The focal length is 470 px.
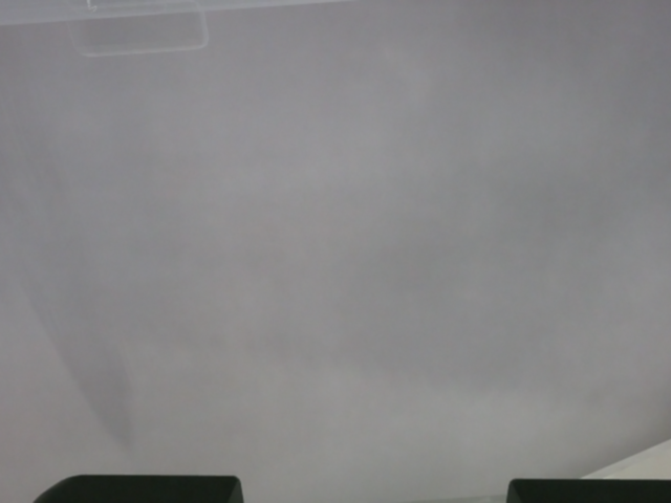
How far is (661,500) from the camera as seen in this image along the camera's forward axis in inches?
1.65

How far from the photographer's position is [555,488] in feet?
0.143

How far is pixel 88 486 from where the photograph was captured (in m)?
0.046

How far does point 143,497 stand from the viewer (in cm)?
4.5

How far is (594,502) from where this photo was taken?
4.2cm

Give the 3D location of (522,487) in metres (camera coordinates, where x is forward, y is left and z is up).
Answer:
(0.044, -0.018, -0.022)

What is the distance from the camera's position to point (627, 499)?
0.138 feet

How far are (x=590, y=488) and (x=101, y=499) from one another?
4.6cm

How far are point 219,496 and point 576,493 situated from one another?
3.3 cm

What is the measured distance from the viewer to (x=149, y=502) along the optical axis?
0.044 metres

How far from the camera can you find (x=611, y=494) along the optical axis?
4.3 cm

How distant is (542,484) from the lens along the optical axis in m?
0.044

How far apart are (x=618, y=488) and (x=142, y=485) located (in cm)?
4.6

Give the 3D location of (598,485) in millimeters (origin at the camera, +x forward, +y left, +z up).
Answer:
(44, -25, -22)

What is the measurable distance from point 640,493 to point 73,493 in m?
0.054

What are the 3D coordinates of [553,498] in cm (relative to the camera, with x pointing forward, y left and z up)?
(4.3, -2.0, -2.2)
